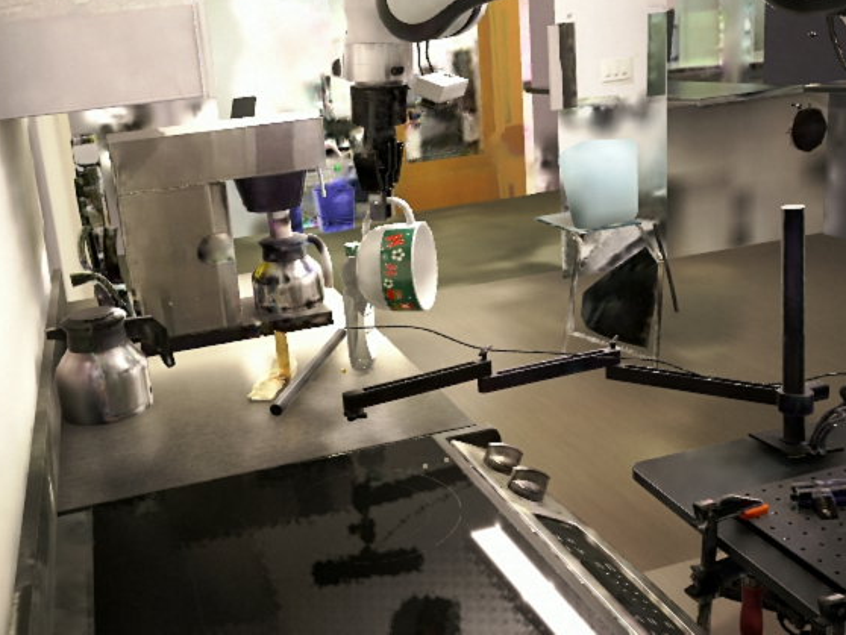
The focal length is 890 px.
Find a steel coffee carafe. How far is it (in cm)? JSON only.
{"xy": [97, 358], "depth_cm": 152.5}
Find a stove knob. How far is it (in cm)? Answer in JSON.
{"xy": [526, 478], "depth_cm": 120.4}
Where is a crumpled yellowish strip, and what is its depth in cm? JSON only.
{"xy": [282, 358], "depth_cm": 160.5}
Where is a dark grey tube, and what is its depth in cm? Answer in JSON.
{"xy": [316, 364], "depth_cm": 166.2}
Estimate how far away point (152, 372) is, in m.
1.76
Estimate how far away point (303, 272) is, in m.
1.94
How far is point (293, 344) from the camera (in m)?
1.84
